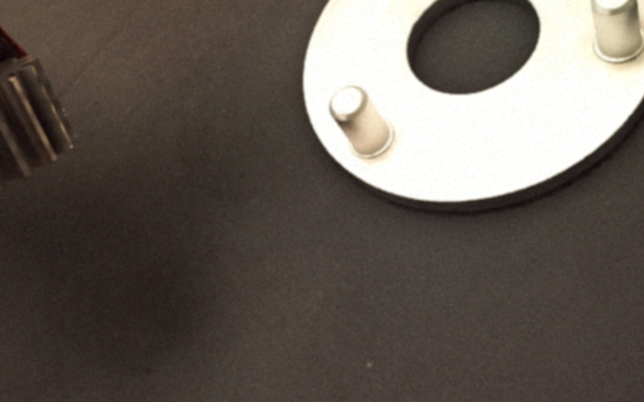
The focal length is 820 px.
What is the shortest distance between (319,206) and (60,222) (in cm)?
12.2

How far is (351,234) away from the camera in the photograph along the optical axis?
29.4 centimetres

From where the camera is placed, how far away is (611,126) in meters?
0.264

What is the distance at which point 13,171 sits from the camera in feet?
0.733

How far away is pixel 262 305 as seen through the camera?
0.968 ft

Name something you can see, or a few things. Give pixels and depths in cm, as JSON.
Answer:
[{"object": "silver carrier plate", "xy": [360, 92], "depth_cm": 27.8}]

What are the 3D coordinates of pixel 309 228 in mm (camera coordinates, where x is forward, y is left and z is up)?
(302, 4, -10)

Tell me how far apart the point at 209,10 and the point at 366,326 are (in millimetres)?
180

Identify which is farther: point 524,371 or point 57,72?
point 57,72

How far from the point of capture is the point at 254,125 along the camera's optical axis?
0.336 metres

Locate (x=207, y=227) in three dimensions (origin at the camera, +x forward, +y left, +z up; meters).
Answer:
(0.321, 0.045, -0.010)

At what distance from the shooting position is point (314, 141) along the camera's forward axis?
0.320m

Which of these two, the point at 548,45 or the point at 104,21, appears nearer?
the point at 548,45

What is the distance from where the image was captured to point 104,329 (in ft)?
1.043

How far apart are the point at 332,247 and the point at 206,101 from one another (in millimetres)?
99

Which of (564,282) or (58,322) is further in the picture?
(58,322)

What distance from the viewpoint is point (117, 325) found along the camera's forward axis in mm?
317

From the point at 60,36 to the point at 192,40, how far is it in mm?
82
